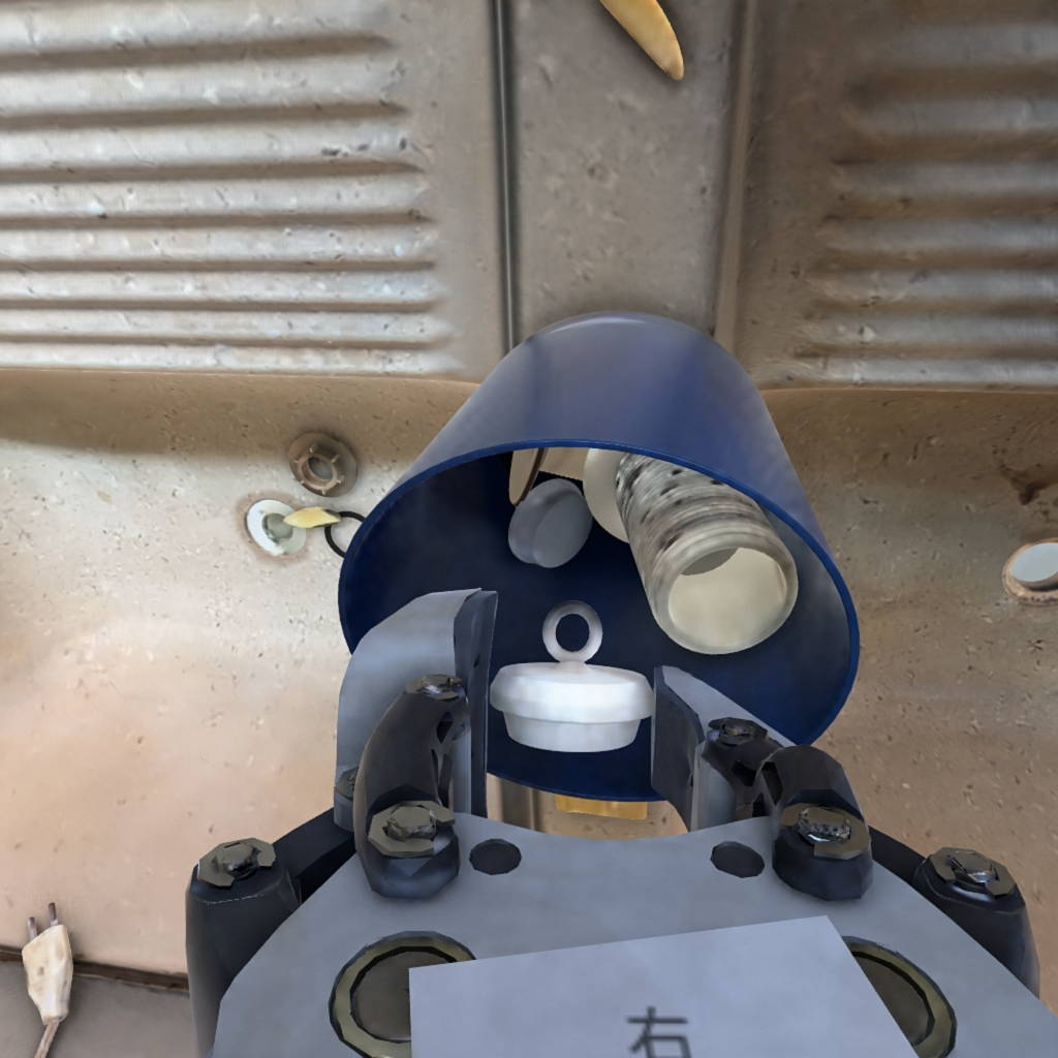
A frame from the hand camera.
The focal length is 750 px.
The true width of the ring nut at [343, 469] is 6.0 cm.
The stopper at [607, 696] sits 14.3 cm from the camera.
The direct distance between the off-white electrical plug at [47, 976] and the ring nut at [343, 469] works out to 39.8 cm.
